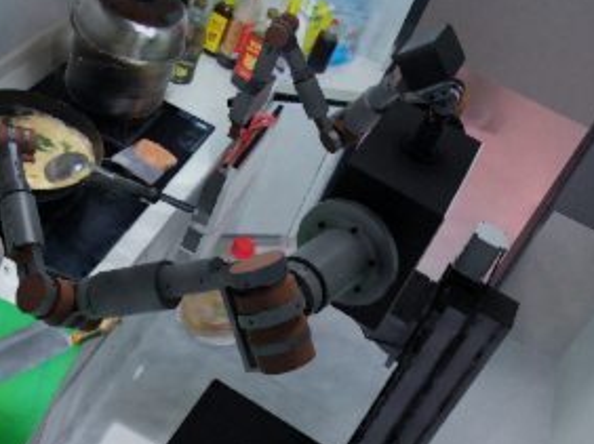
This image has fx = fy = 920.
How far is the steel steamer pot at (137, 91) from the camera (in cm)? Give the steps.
Actual size ≈ 24.7 cm
Edges: (69, 60), (168, 84)
Size in pixels = sqrt((168 - 69)^2 + (84 - 60)^2) = 102 px
Depth = focal length * actual size / size in pixels = 920 * 24.7 / 102 = 222.8 cm
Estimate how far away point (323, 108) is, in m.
2.24
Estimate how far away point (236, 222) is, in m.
3.25
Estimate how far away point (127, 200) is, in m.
2.16
